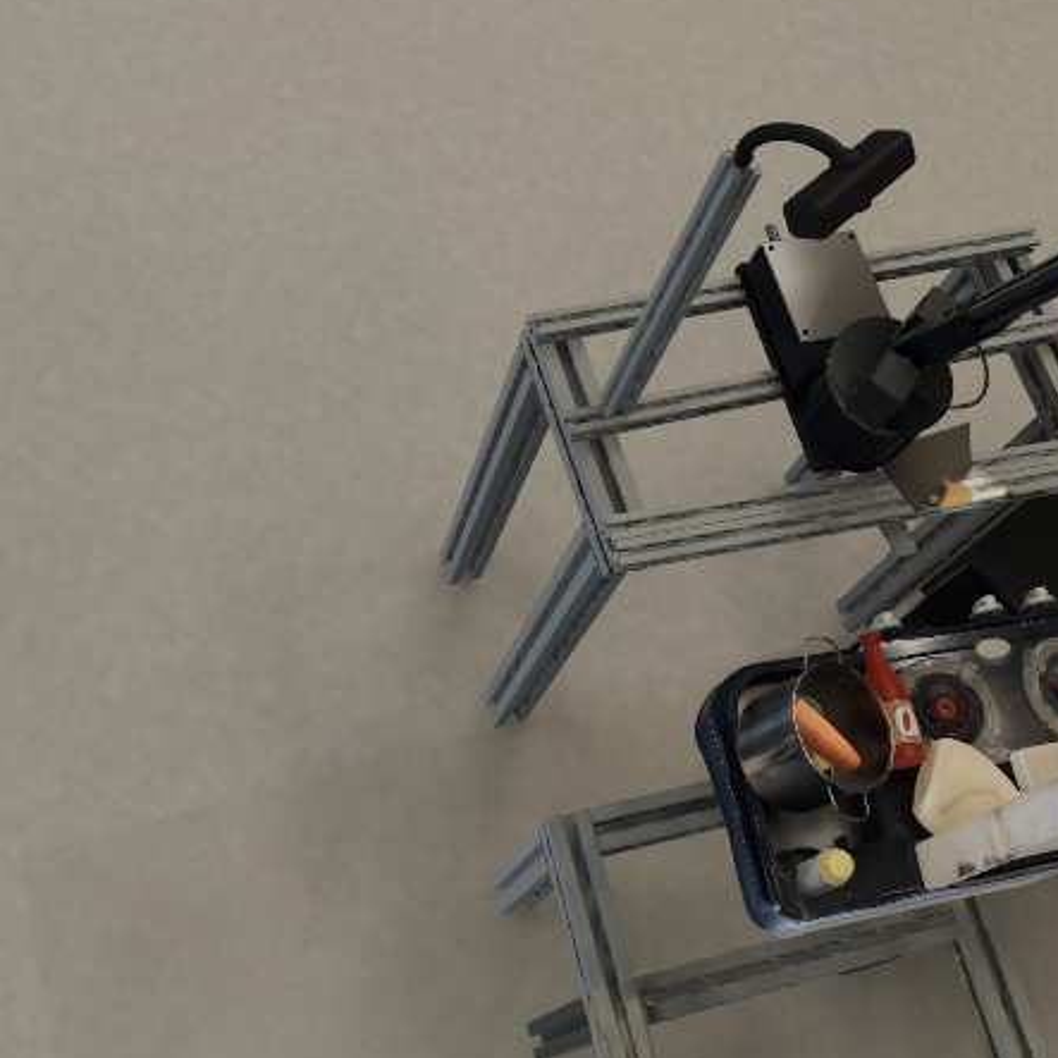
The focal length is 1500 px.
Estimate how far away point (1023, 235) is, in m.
1.33
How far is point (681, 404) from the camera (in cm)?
117.8
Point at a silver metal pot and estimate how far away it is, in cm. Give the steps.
Position in the image: (770, 774)
Edge pixels: (768, 802), (873, 688)
Size in the image = √((873 - 768)² + (802 - 688)²) = 155 px
Physical size ≈ 11.2 cm
Depth = focal length × physical size / size in the image = 1500 × 11.2 / 155 = 108.4 cm
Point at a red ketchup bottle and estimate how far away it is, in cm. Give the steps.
Position in the image: (870, 646)
Edge pixels: (870, 633), (912, 766)
Size in the image = √((912 - 870)² + (766 - 633)²) = 139 px
Physical size ≈ 10.3 cm
Depth = focal length × physical size / size in the image = 1500 × 10.3 / 139 = 111.2 cm
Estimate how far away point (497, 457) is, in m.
1.37
